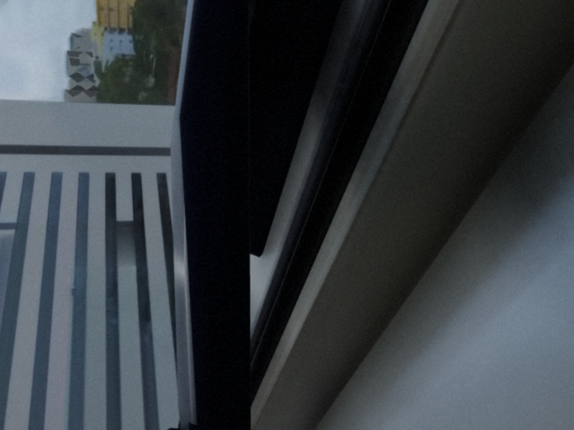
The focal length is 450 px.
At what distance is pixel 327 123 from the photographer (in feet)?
0.38

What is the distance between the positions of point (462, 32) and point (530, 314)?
6.6 cm

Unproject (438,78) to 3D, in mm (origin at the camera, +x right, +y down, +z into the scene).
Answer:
(29, -27, 97)

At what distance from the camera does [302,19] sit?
0.358 ft

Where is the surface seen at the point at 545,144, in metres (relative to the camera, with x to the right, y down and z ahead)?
(0.056, -0.015, 0.110)

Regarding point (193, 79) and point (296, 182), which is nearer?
point (193, 79)

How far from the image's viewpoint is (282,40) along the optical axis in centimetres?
11.1

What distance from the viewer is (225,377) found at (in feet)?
0.27

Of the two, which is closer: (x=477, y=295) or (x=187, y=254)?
(x=187, y=254)

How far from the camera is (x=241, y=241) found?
8.8 centimetres

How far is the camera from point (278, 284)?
158mm

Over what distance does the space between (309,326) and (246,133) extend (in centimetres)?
8.1

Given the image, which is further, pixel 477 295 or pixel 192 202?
pixel 477 295

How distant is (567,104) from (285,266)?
0.09 metres

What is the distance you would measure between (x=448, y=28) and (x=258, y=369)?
5.58 inches

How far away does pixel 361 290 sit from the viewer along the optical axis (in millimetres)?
144

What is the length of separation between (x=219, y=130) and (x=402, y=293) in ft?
0.29

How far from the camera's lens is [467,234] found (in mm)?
131

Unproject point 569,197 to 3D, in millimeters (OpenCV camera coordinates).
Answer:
(58, -3, 105)

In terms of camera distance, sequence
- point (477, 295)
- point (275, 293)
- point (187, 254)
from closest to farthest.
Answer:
1. point (187, 254)
2. point (477, 295)
3. point (275, 293)

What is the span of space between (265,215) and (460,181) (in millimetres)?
58

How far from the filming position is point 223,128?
0.295 feet

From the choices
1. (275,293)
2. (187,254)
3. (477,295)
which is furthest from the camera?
(275,293)
